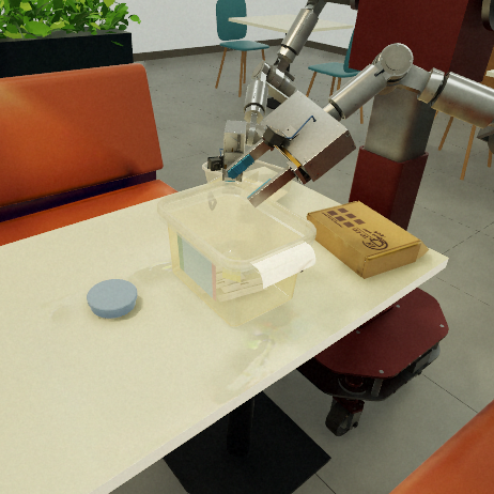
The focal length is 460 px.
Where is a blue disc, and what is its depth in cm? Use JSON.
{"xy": [122, 302], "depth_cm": 80.5}
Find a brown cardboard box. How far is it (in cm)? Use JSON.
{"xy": [356, 226], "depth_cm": 100.6}
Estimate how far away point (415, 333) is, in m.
1.417
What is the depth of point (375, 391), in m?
1.312
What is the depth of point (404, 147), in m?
1.152
